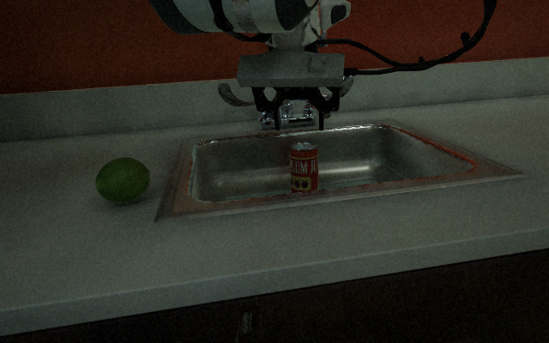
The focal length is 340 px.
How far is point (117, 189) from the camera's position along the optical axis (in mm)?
407

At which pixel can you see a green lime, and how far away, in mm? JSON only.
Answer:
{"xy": [126, 179], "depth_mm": 410}

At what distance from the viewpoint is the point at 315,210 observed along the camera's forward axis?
393 millimetres

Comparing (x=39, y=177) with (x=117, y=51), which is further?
(x=117, y=51)

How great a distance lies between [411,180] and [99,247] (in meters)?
0.382

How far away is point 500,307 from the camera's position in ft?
1.188

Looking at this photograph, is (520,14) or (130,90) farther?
(520,14)

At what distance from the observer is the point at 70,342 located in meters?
0.285

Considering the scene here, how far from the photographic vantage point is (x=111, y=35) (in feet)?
2.470

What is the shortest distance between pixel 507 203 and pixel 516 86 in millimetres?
762

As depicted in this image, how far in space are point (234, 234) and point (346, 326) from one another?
0.142m

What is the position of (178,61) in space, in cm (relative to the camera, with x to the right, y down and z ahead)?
(-22.4, -25.8, 79.5)

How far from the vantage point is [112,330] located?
0.288 metres

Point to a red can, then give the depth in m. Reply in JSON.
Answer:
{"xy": [300, 171], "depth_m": 0.648}

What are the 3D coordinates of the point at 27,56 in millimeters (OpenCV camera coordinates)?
(-538, -251, 739)

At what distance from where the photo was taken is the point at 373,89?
88.7 cm

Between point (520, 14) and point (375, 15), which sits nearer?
point (375, 15)

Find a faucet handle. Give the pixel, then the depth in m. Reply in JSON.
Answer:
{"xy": [222, 90], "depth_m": 0.711}

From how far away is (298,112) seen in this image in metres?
0.873

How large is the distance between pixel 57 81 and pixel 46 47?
0.240 ft
